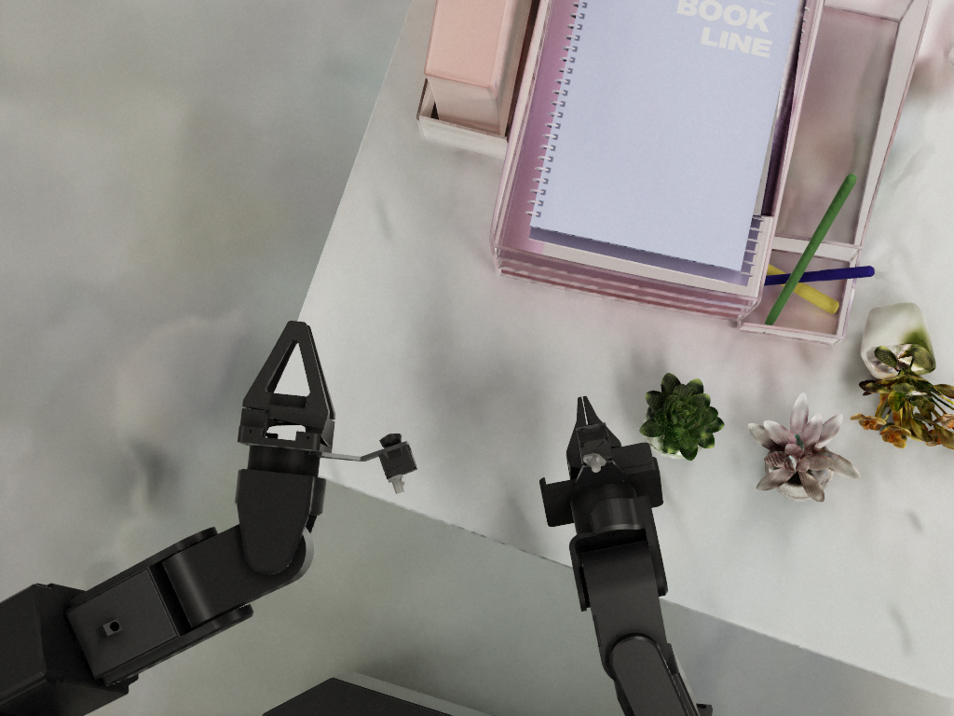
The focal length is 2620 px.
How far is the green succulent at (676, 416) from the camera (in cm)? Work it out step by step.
Actual size ≈ 6.4 cm
Opposite edges: (661, 391), (698, 451)
Size in pixels = √((698 − 661)² + (451 − 391)²) = 70 px
Depth = focal length × actual size ÷ size in pixels = 2620 × 6.4 ÷ 70 = 239.5 cm
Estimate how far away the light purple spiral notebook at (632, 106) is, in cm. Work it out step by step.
Actual size ≈ 18.4 cm
Opposite edges: (553, 89), (769, 136)
Size in pixels = √((769 − 553)² + (136 − 89)²) = 221 px
Depth = focal length × actual size ÷ size in pixels = 2620 × 18.4 ÷ 221 = 218.1 cm
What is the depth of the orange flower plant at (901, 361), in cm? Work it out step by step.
Actual size ≈ 13.3 cm
Opposite edges: (901, 303), (901, 448)
Size in pixels = 448 − 303 = 145 px
Depth = focal length × actual size ÷ size in pixels = 2620 × 13.3 ÷ 145 = 240.3 cm
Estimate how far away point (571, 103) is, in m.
2.189
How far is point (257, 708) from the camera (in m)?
3.157
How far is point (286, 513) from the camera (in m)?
2.049
